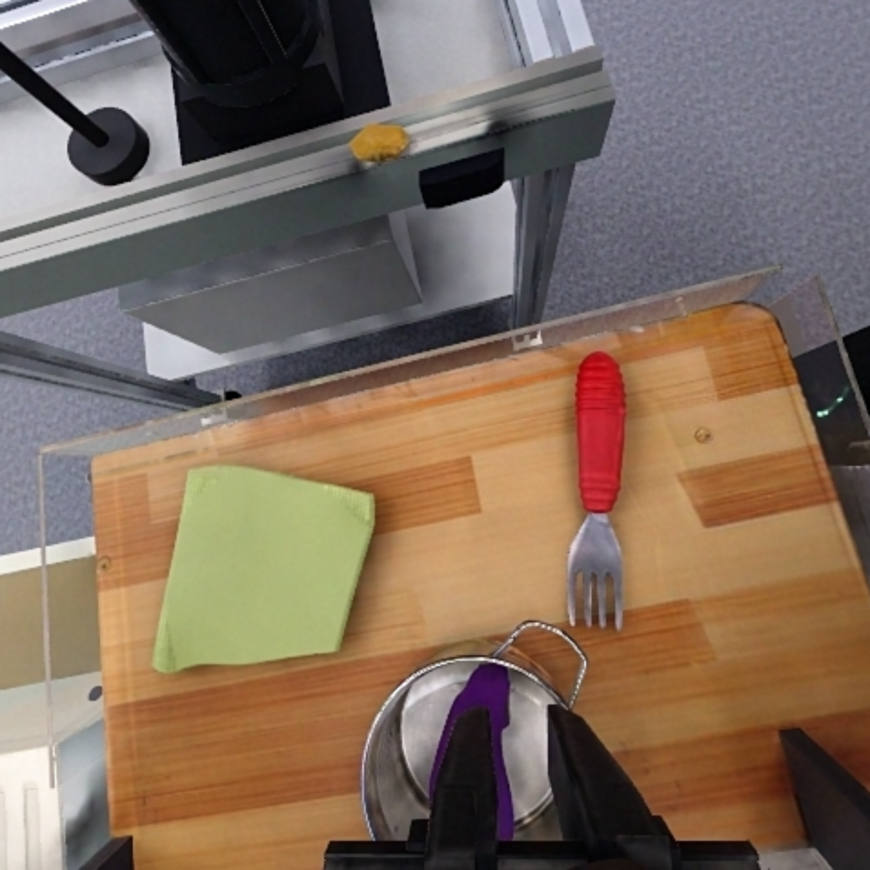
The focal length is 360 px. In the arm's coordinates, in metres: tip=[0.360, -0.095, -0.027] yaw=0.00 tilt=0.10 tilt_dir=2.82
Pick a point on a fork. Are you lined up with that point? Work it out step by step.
Fork: at (601, 490)
Spot straight below the gripper: (514, 663)
Gap right in the picture ≈ 0.041 m
Gap up in the picture ≈ 0.083 m
Picture right, in the arm's axes = (cos(yaw), sin(yaw)) = (cos(0.00), sin(0.00)) = (1.000, 0.000)
Picture up, in the arm's axes = (-sin(yaw), cos(yaw)) = (0.000, 1.000)
Move = gap right × picture right + gap up × picture up = 0.041 × (1.000, 0.000) + 0.083 × (0.000, 1.000) = (0.041, 0.083) m
New position = tip + move = (0.360, -0.095) + (0.041, 0.083) = (0.401, -0.012) m
Distance to move = √(0.041² + 0.083²) = 0.093 m
Lined up (within 0.02 m)? 0.093 ≥ 0.02, so no
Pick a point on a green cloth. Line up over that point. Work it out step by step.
Green cloth: at (264, 556)
Spot straight below the gripper: (514, 663)
Gap right in the picture ≈ -0.124 m
Gap up in the picture ≈ 0.049 m
Picture right, in the arm's axes = (cos(yaw), sin(yaw)) = (cos(0.00), sin(0.00)) = (1.000, 0.000)
Picture up, in the arm's axes = (-sin(yaw), cos(yaw)) = (0.000, 1.000)
Move = gap right × picture right + gap up × picture up = -0.124 × (1.000, 0.000) + 0.049 × (0.000, 1.000) = (-0.124, 0.049) m
New position = tip + move = (0.360, -0.095) + (-0.124, 0.049) = (0.236, -0.046) m
Distance to move = √((-0.124)² + 0.049²) = 0.133 m
Lined up to begin with (within 0.02 m)? 0.133 ≥ 0.02, so no
